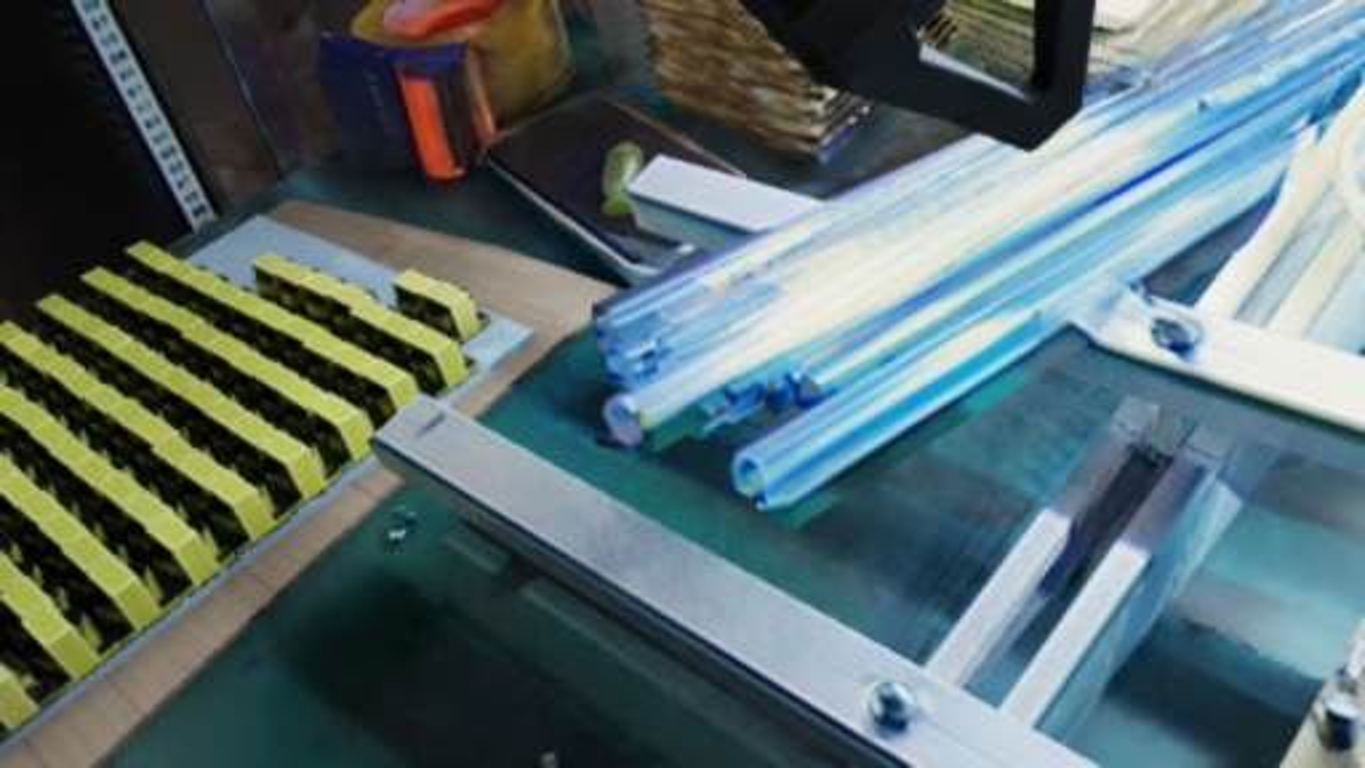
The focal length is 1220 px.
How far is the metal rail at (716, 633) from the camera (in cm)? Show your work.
Real size: about 2.7 cm
Edge pixels: (698, 667), (750, 573)
Apparent size = sqrt((750 - 698)^2 + (667 - 573)^2) = 107 px
Depth = focal length * real size / apparent size = 1220 * 2.7 / 107 = 30.8 cm
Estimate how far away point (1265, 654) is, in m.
0.334
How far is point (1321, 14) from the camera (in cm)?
53.0
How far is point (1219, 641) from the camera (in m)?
0.340
